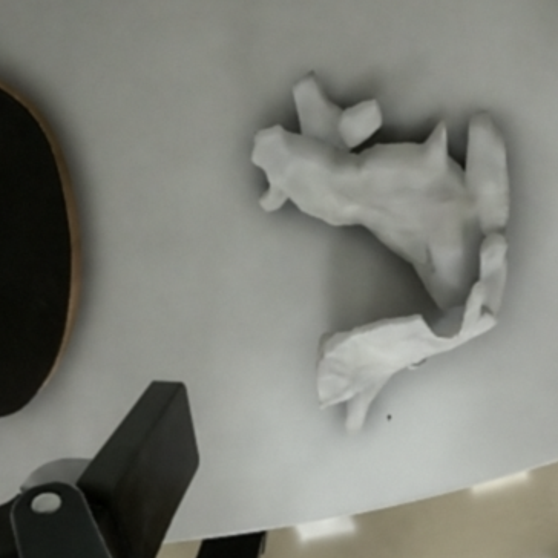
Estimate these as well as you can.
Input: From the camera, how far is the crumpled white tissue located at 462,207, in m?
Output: 0.172
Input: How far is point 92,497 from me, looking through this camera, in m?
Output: 0.078
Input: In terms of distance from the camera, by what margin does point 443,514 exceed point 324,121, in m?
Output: 1.096
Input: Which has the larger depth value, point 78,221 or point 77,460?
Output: point 78,221
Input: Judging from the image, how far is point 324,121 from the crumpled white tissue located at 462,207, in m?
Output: 0.055
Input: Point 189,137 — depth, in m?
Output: 0.196
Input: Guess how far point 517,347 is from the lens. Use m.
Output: 0.200
